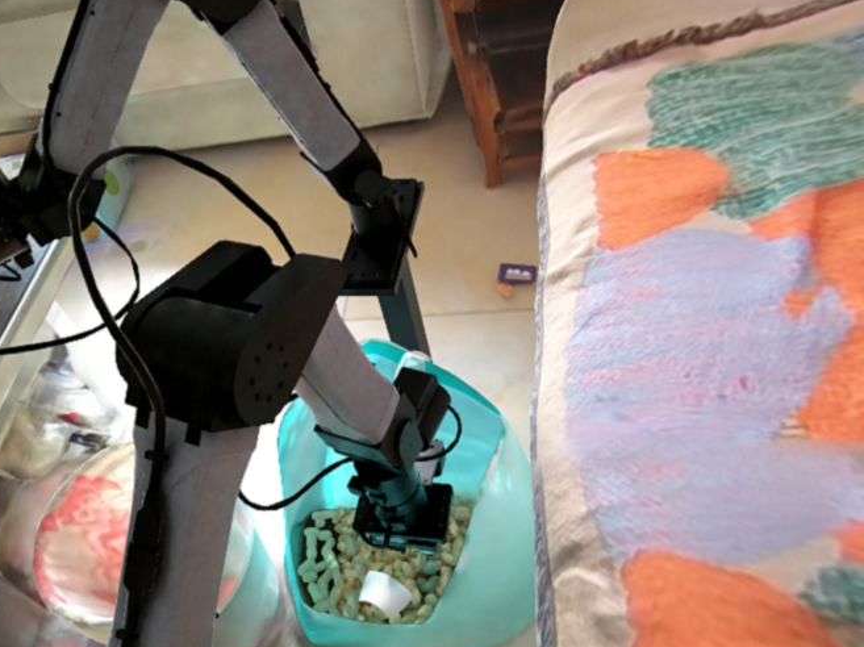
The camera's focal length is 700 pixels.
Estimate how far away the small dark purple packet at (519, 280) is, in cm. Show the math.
Real size ≈ 7.0 cm
Edges: (495, 278), (534, 282)
Size in pixels = √((534 − 495)² + (282 − 278)²) = 39 px
Distance from the camera = focal length × real size / size in pixels = 700 × 7.0 / 39 = 125.6 cm
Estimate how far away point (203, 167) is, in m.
0.449
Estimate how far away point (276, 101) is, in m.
0.720
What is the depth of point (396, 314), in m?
1.007
